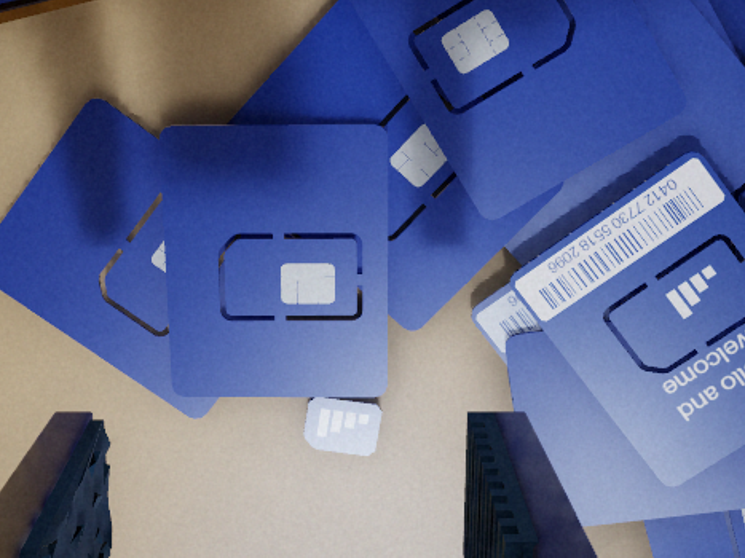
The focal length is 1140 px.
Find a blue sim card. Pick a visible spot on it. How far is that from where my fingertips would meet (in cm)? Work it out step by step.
Where the fingertips would meet: at (290, 484), depth ~ 17.7 cm
Blue sim card: at (316, 354), depth ~ 22.8 cm
Ahead = object depth - fingertip depth = 22.8 - 17.7 = 5.1 cm
Right of the fingertips ~ 0.3 cm
Down from the fingertips ~ -1.5 cm
Total distance = sqrt(ahead**2 + right**2 + down**2) = sqrt(5.1**2 + 0.3**2 + (-1.5)**2) = 5.3 cm
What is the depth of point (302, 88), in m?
0.216
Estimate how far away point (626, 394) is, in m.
0.226
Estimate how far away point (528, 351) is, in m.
0.227
